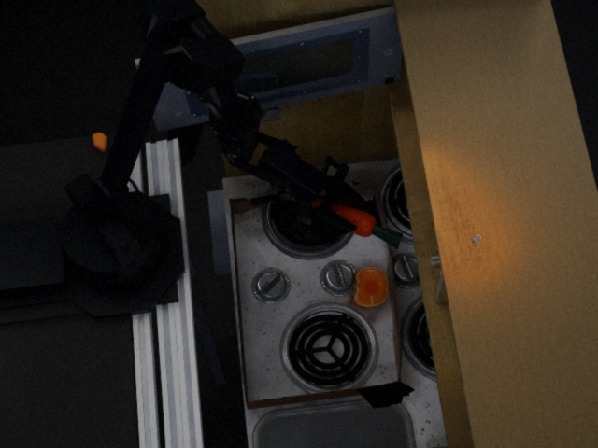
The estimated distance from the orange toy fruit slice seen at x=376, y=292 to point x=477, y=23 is 45 centimetres.
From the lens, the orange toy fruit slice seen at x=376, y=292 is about 152 centimetres away.
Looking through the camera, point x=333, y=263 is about 155 centimetres away.
